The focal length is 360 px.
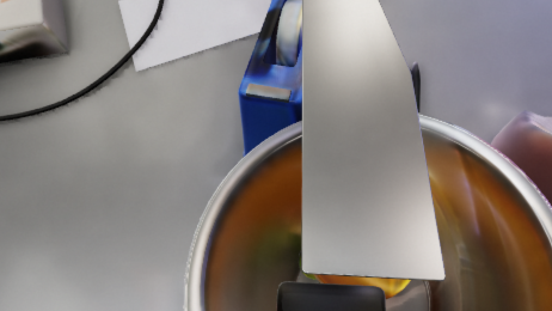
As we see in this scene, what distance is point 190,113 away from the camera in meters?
0.350

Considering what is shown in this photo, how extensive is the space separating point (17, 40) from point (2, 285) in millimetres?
227

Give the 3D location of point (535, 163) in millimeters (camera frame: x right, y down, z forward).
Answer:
(168, 6, 214)

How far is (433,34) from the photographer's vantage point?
0.357m

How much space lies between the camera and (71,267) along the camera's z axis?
0.960ft

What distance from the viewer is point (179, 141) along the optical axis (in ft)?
1.101

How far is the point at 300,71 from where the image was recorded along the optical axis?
245 millimetres

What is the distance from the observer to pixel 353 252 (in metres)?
0.113

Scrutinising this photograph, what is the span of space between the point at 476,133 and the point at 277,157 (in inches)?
7.86

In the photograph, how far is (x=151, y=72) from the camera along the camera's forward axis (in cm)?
38.0

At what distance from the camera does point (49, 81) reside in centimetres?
39.1

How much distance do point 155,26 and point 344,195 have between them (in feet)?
1.141

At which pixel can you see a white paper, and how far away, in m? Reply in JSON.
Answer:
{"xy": [225, 16], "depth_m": 0.402}

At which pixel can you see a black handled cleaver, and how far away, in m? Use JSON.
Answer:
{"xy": [349, 148], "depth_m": 0.131}

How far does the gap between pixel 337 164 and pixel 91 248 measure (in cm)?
24.6

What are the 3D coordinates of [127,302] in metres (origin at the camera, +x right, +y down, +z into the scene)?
(-0.105, 0.111, 0.272)

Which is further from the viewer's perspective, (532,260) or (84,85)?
(84,85)
